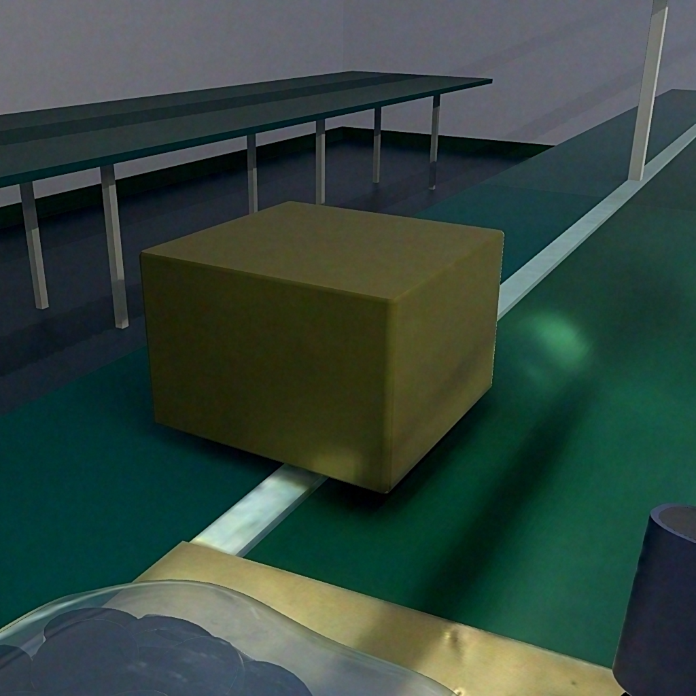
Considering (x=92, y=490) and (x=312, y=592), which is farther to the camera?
(x=92, y=490)

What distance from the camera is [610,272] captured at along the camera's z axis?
1614 millimetres

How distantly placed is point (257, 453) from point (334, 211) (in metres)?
0.337

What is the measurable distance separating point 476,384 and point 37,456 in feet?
1.653

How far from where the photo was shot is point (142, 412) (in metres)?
1.020

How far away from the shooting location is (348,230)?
948mm

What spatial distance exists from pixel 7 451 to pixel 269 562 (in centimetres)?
35.7

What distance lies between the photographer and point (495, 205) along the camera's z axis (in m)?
2.101

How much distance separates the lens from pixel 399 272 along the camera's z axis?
0.803 metres

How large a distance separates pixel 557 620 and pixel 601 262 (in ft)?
3.643

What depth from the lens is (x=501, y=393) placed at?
1104 millimetres

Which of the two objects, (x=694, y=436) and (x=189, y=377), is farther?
(x=694, y=436)

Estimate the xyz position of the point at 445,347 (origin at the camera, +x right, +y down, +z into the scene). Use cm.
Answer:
(10.1, 0.0, 85.8)

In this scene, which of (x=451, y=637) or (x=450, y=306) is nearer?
(x=451, y=637)

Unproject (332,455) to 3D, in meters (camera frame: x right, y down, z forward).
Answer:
(-0.016, 0.106, 0.819)

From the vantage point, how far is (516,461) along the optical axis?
3.083 feet

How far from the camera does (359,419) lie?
78.7 centimetres
